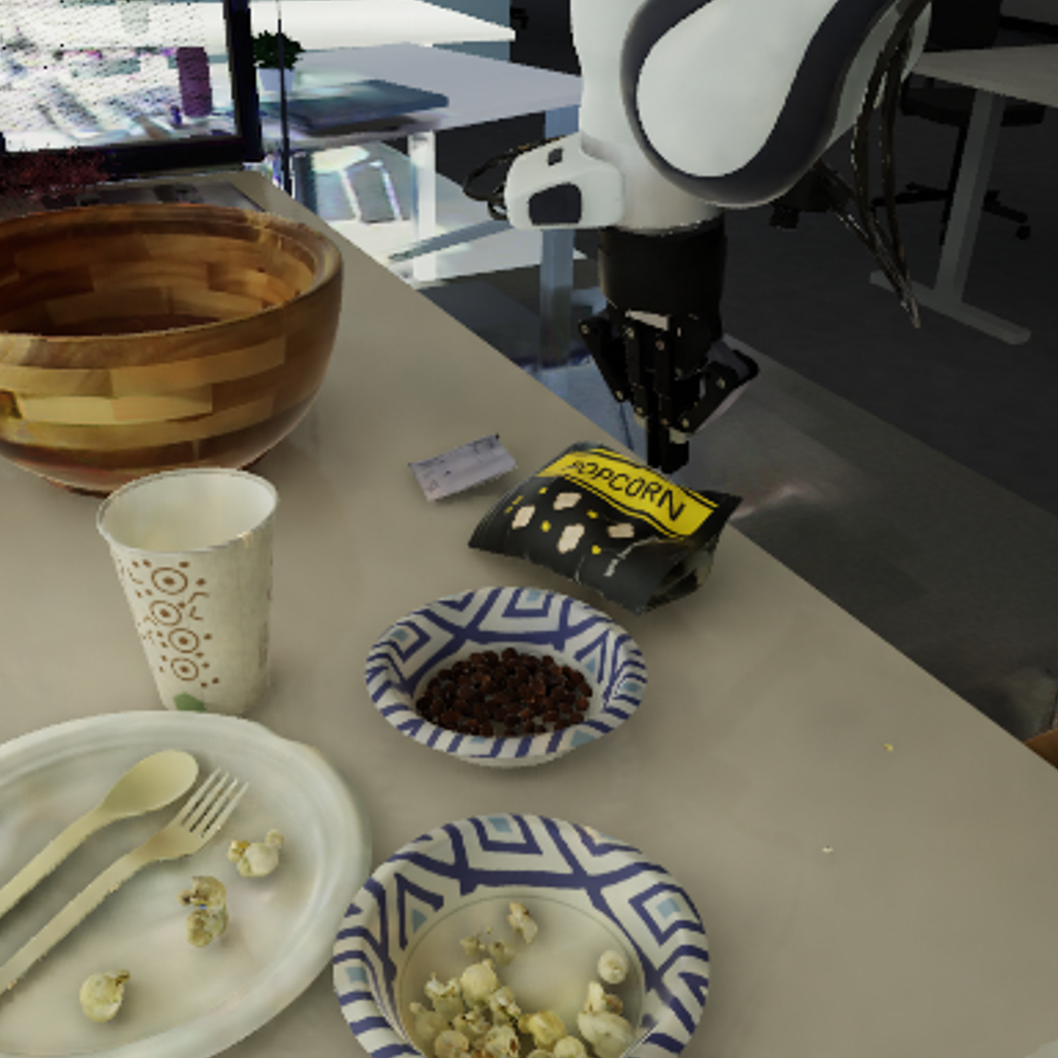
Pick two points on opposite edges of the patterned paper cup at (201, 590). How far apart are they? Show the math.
Real span ≈ 7.3 cm
Edges: (124, 587), (272, 594)
Span in pixels = √((272 − 124)² + (594 − 587)²) = 148 px
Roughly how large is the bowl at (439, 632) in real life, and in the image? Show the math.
Real span ≈ 14.7 cm
Edges: (366, 676), (646, 676)
Span in pixels = 646 − 366 = 280 px
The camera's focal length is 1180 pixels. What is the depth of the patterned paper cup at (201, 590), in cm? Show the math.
Distance from the camera = focal length × real span ÷ span in pixels = 1180 × 7.3 ÷ 148 = 58.2 cm
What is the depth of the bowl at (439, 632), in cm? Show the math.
Distance from the camera = focal length × real span ÷ span in pixels = 1180 × 14.7 ÷ 280 = 62.0 cm
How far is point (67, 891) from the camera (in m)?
0.530
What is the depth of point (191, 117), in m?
2.247
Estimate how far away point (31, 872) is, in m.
0.525
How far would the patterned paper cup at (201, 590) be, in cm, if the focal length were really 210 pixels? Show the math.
Distance from the camera = focal length × real span ÷ span in pixels = 210 × 7.3 ÷ 148 = 10.4 cm
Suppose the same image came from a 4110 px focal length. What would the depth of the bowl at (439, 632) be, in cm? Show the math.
Distance from the camera = focal length × real span ÷ span in pixels = 4110 × 14.7 ÷ 280 = 215.8 cm
